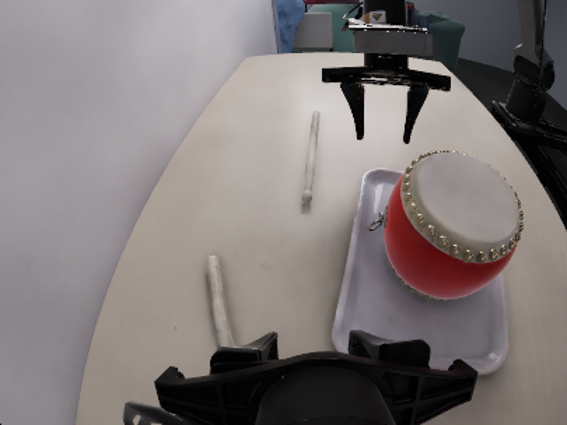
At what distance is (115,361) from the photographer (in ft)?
0.722

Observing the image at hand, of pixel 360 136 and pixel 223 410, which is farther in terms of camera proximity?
pixel 360 136

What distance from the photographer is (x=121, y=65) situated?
0.892ft

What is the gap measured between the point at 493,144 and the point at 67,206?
0.695 metres

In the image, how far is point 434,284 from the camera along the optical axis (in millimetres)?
180

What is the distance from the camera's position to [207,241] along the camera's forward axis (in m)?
0.314

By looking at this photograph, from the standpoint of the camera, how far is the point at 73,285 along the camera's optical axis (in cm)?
22.3

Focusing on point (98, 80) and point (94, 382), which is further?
point (98, 80)

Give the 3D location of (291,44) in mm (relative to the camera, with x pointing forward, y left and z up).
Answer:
(1440, -37, 1119)

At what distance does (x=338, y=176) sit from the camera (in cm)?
35.8

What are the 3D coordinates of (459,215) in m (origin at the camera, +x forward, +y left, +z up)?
(0.161, -0.133, -0.003)

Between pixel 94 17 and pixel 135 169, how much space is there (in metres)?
0.235

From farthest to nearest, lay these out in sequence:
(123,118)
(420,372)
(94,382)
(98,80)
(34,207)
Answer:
(123,118) > (98,80) > (94,382) > (34,207) > (420,372)

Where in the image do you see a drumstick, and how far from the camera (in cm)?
(216,292), 25.3 cm

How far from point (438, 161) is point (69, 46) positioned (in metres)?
0.419

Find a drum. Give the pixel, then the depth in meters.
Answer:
(458, 228), 0.155 meters

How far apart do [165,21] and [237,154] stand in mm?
297

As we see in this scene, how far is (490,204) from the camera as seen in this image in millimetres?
160

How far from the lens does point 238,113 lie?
511 mm
